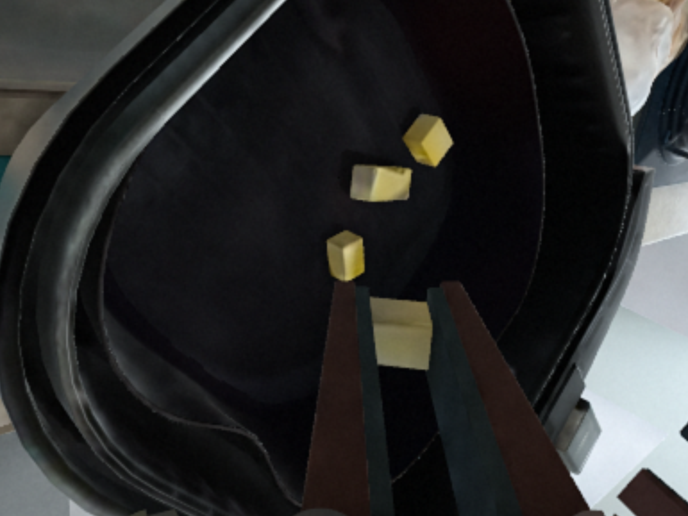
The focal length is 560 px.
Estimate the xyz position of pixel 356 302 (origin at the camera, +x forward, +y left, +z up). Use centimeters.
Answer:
(11.8, -0.2, -0.9)

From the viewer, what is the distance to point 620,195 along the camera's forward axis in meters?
0.289

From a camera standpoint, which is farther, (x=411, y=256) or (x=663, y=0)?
(x=663, y=0)

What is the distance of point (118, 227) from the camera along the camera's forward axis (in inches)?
7.73

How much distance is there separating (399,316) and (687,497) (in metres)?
1.689

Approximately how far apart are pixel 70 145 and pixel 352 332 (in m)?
0.065

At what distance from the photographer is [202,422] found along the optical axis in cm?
17.7

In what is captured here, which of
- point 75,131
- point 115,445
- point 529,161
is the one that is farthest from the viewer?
point 529,161

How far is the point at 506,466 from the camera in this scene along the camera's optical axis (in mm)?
79

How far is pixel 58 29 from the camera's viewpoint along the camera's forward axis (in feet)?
0.990

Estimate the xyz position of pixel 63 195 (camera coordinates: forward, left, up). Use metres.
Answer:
(0.118, 0.060, 0.013)

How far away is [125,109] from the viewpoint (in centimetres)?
12.1

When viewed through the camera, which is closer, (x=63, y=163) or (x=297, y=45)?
(x=63, y=163)

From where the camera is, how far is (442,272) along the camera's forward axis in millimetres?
320

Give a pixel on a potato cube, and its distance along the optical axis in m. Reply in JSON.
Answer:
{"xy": [344, 252], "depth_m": 0.259}

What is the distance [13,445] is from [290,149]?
0.706 m

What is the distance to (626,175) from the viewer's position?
283 millimetres

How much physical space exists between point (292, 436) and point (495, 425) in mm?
195
